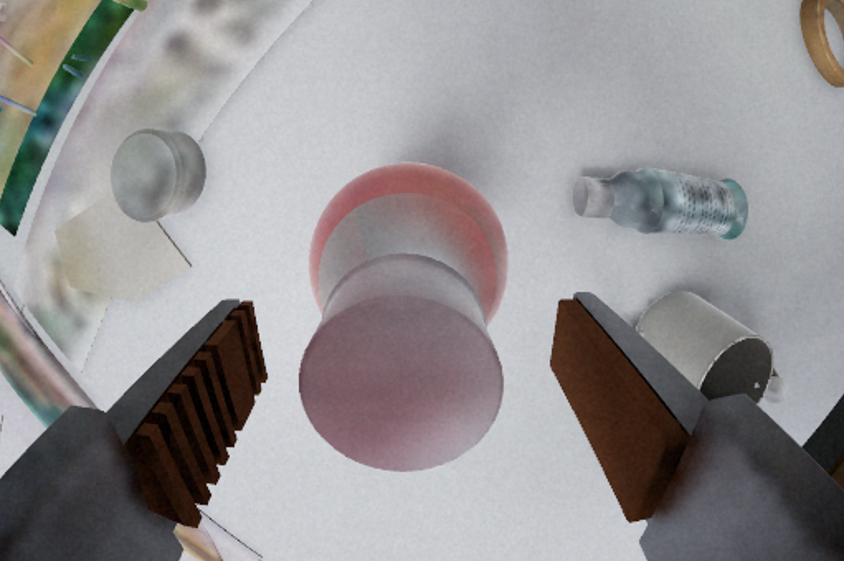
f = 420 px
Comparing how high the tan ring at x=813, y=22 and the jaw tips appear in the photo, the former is higher.
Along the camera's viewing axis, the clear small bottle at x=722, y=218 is 23.3 cm out.
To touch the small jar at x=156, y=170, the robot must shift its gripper 15.6 cm to the left, 2.4 cm up and 16.4 cm forward.
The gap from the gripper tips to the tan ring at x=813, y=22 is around 45.0 cm.
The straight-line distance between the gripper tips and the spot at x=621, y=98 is 26.4 cm.
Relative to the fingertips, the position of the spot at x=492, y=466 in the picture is lower.
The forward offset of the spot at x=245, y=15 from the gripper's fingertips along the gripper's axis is 21.3 cm.
